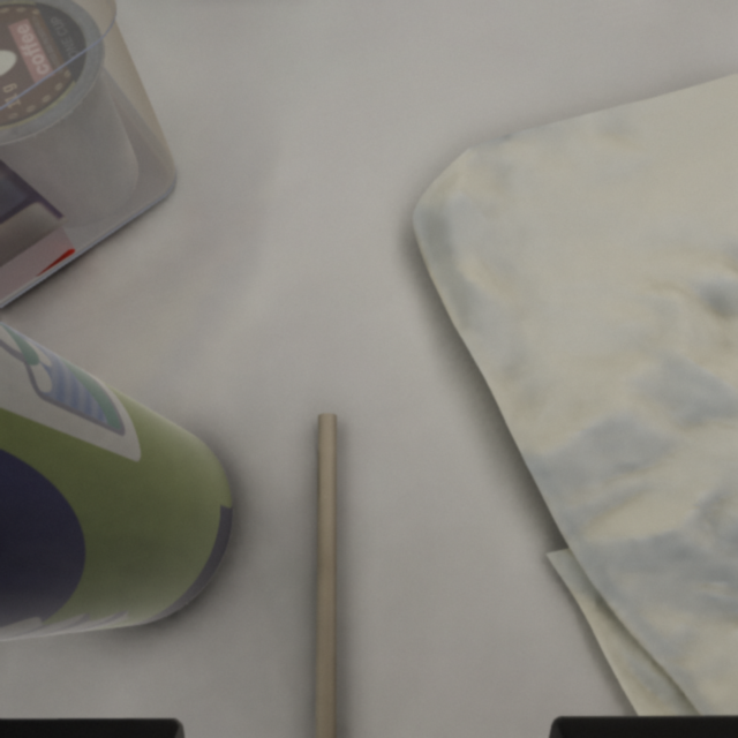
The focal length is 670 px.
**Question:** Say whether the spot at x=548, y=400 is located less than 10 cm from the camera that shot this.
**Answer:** No.

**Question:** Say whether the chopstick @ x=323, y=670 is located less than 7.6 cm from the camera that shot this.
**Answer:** No.

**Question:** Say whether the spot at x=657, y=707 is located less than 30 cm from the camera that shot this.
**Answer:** Yes.

